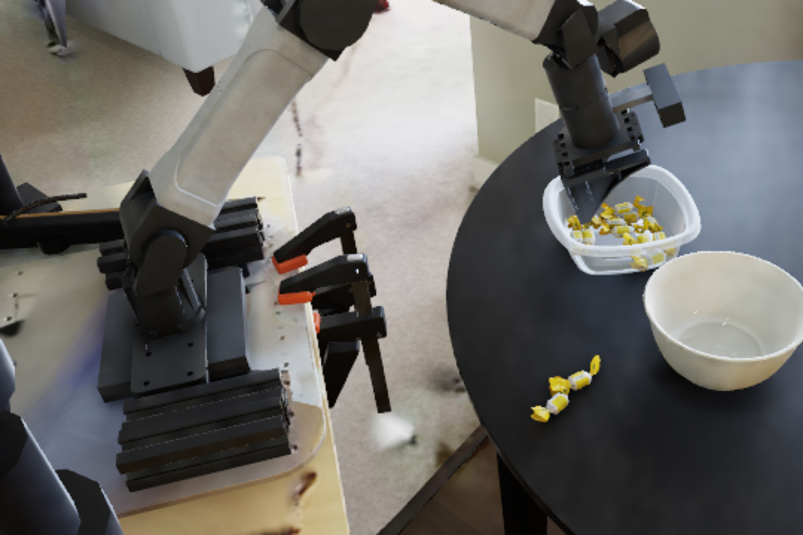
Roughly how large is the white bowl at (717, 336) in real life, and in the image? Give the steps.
Physical size: about 15.9 cm
Opposite edges: (670, 261), (778, 368)
Size in the image = sqrt((778 - 670)^2 + (368 - 261)^2) = 152 px
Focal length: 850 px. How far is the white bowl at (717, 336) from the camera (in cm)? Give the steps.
Depth = focal length * physical size / size in the image = 850 * 15.9 / 152 = 88.9 cm
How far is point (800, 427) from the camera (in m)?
0.820
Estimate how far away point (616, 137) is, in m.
0.945
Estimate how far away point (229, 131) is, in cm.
75.3
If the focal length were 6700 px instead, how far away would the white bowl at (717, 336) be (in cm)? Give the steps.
Depth = focal length * physical size / size in the image = 6700 * 15.9 / 152 = 700.9 cm
